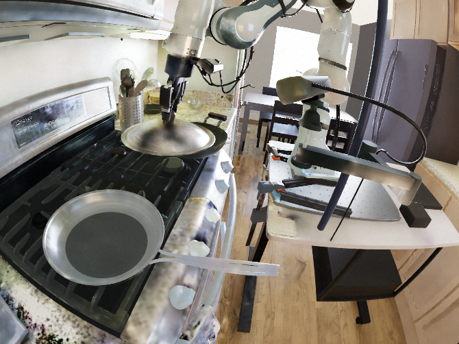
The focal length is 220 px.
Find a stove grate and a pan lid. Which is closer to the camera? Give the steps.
Stove grate: at (92, 308), depth ≈ 25.7 cm
Pan lid: at (185, 135), depth ≈ 54.5 cm
Compare the depths: 25.7 < 54.5
Answer: stove grate
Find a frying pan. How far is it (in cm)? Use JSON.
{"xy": [129, 234], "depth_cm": 41.9}
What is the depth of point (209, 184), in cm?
65.5
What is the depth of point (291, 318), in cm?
97.6
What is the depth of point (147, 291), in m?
0.324
